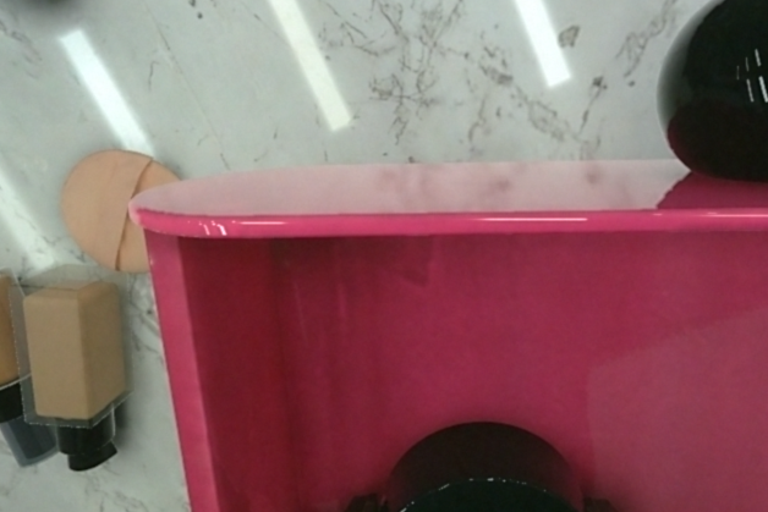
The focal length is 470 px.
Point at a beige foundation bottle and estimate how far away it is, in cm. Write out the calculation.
Position in the image: (55, 308)
Edge pixels: (66, 263), (78, 427)
Span in the image = √((78 − 66)² + (427 − 263)²) = 164 px
Physical span ≈ 7.7 cm
Depth = focal length × physical span ÷ span in the image = 470 × 7.7 ÷ 164 = 22.1 cm
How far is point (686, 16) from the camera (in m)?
0.21
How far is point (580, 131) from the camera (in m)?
0.22
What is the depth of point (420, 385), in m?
0.10
